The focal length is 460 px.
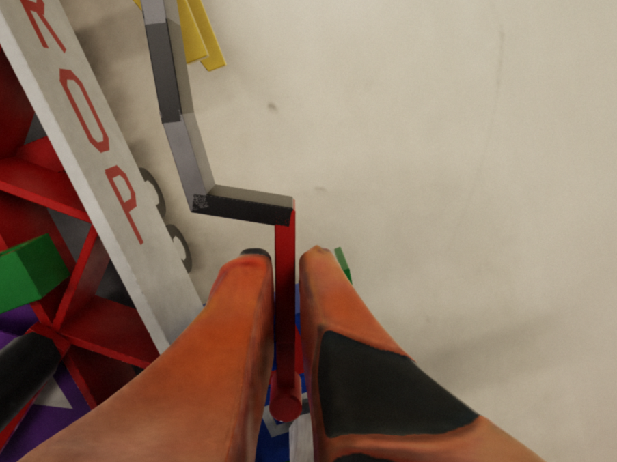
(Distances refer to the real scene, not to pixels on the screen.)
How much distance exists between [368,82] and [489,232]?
0.083 metres

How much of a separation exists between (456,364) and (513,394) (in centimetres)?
3.3

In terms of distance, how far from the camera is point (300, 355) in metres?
0.146

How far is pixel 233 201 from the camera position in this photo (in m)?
0.097

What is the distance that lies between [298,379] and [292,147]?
10.1cm

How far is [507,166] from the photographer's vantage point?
0.196 meters

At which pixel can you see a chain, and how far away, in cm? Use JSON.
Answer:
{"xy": [195, 160], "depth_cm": 9.5}

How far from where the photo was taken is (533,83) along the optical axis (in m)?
0.187

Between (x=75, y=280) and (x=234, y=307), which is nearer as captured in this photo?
(x=234, y=307)

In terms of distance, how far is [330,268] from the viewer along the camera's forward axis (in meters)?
0.092

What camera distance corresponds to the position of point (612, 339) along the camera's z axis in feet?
0.723

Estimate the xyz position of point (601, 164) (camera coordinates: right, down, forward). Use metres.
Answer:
(0.122, -0.028, 0.197)

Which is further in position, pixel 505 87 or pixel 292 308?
pixel 505 87

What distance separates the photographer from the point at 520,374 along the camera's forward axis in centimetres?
22.4

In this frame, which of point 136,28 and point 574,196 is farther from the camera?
point 574,196

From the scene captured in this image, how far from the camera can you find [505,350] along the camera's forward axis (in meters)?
0.220

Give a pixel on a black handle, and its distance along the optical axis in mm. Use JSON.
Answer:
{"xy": [14, 380], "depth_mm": 113}

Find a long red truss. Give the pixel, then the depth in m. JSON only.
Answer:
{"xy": [46, 64], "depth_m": 0.120}

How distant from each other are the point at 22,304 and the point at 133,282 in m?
0.028

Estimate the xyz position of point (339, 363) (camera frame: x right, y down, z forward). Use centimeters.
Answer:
(0.4, 1.8, 6.3)
